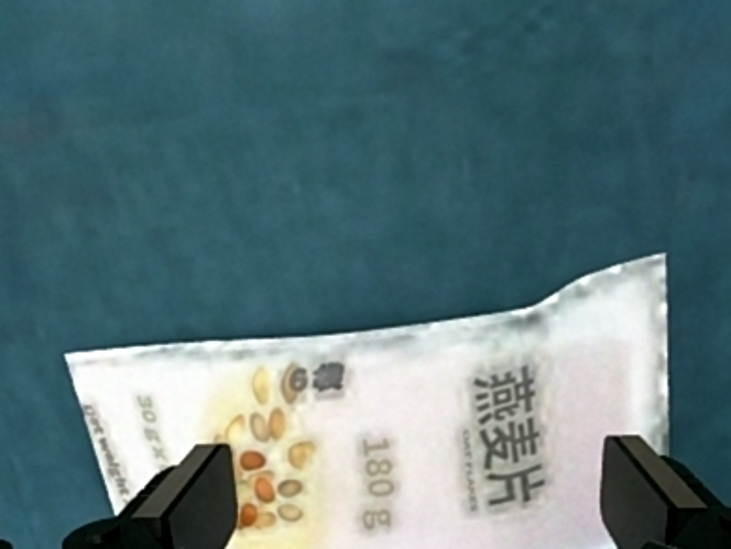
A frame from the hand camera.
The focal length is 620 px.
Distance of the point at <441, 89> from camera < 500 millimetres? yes
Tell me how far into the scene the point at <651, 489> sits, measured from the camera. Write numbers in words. one hundred five millimetres
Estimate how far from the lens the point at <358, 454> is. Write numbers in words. two hundred twelve millimetres
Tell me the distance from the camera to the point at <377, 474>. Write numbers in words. two hundred twelve millimetres
